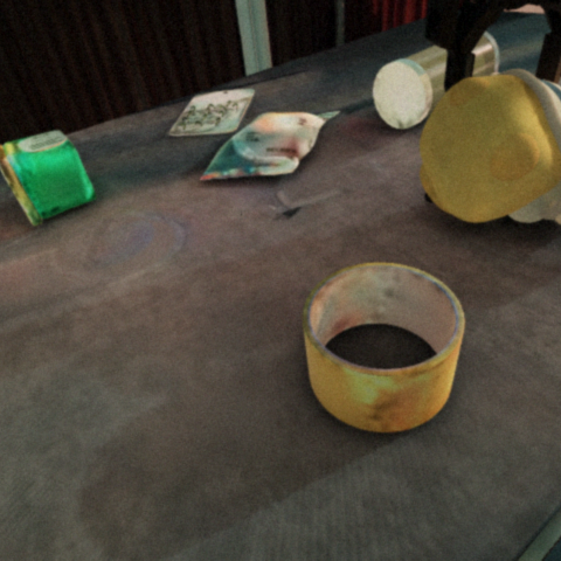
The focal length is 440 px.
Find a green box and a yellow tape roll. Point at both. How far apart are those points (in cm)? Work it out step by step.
Green box: at (67, 188), depth ≈ 44.9 cm
Yellow tape roll: at (323, 320), depth ≈ 27.7 cm
Difference in the image plane ≈ 27.3 cm
Depth difference = 44.9 - 27.7 = 17.2 cm
Distance = sqrt(difference in the image plane^2 + depth difference^2) = sqrt(27.3^2 + 17.2^2) = 32.3 cm
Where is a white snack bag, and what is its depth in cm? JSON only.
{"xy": [262, 144], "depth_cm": 48.7}
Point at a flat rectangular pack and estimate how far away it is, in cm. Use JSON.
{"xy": [227, 115], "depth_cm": 62.7}
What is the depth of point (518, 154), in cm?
28.0
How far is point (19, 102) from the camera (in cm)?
88.2
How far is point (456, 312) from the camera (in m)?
0.23
